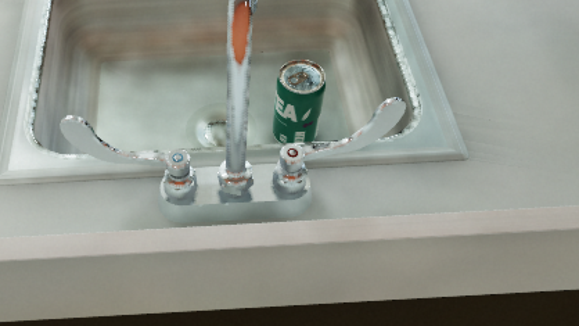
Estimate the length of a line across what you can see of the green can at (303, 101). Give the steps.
Real size ≈ 5.4 cm
Edge pixels: (275, 99), (322, 103)
Apparent size = √((322 − 275)² + (103 − 99)²) = 47 px
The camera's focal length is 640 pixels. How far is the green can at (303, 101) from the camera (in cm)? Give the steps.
Distance = focal length × real size / apparent size = 640 × 5.4 / 47 = 73.5 cm
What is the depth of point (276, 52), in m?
0.91
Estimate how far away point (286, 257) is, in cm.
48.9
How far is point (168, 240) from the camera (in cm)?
48.0
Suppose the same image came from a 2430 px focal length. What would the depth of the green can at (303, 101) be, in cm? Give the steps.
Distance = focal length × real size / apparent size = 2430 × 5.4 / 47 = 279.2 cm
